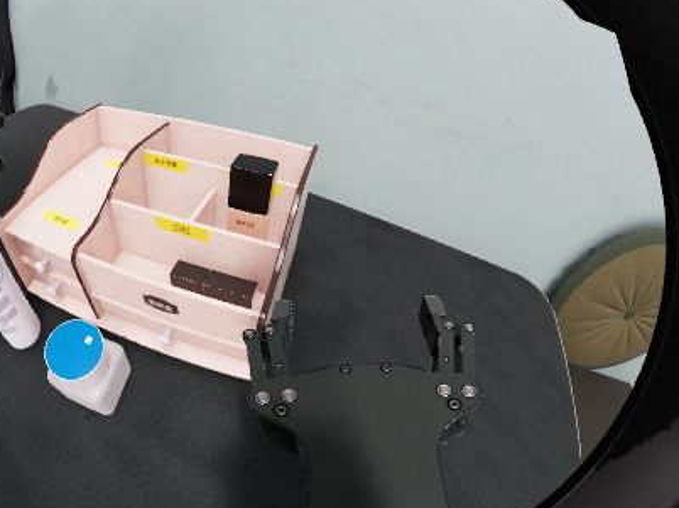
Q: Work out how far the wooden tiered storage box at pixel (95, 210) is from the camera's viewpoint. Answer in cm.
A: Roughly 24.7 cm.
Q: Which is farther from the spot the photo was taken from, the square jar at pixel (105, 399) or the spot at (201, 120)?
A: The spot at (201, 120).
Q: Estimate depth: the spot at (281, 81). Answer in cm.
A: Roughly 42.5 cm.
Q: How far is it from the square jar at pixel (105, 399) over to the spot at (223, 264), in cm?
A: Roughly 15.4 cm.
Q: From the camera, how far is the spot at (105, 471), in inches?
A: Roughly 6.7 in.
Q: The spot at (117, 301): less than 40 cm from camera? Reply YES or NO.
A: YES.
